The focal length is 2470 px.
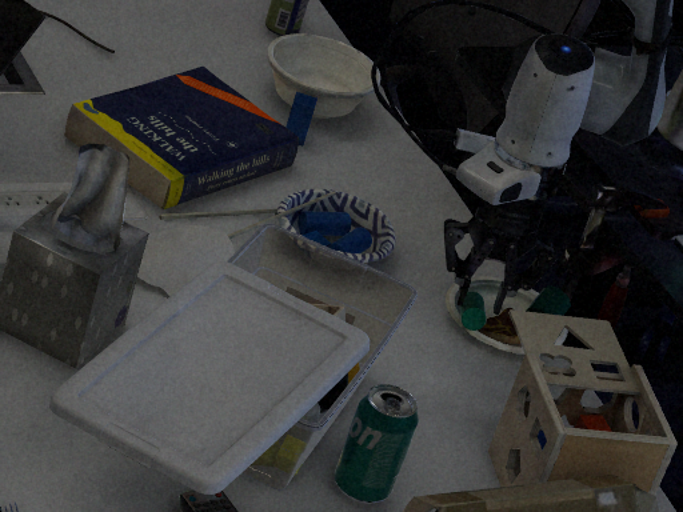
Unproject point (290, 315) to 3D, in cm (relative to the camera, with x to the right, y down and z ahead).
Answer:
(-5.5, 6.4, 265.7)

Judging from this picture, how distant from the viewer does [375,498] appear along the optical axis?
262.7 centimetres

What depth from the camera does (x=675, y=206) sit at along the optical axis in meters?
3.029

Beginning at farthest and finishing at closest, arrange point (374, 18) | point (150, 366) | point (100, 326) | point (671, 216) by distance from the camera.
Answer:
point (374, 18), point (671, 216), point (100, 326), point (150, 366)

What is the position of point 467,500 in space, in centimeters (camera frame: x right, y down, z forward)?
(12.7, 24.7, 248.9)

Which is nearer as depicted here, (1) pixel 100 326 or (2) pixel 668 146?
(1) pixel 100 326

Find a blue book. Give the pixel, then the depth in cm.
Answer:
(224, 134), 310.5 cm

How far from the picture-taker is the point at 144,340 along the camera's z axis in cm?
256.8

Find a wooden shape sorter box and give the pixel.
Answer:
(527, 402)

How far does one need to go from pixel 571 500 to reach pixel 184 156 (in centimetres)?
74.9

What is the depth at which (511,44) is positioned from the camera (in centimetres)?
360.7

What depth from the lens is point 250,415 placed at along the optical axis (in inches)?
98.66

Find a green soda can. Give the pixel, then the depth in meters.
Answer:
(363, 480), 2.612 meters

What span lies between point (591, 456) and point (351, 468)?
255mm

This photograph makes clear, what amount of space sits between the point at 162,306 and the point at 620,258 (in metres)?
0.665

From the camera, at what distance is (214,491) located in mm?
2409

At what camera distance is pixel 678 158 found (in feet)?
10.285

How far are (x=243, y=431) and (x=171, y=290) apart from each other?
1.341ft

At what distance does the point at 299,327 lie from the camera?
2.643 m

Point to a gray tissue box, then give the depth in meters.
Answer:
[80,286], 2.642 meters

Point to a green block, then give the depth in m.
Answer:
(474,319), 2.936 m

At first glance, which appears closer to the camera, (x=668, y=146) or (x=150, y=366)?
(x=150, y=366)
